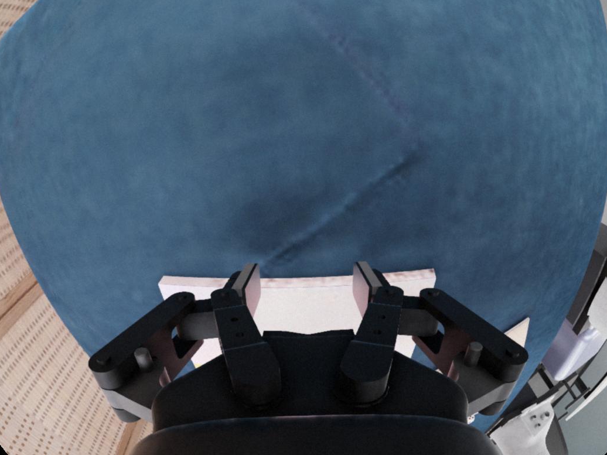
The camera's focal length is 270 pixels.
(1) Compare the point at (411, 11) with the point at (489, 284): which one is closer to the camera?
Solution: point at (411, 11)
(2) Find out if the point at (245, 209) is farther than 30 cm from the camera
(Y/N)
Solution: N
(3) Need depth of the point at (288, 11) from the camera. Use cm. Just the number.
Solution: 11.5
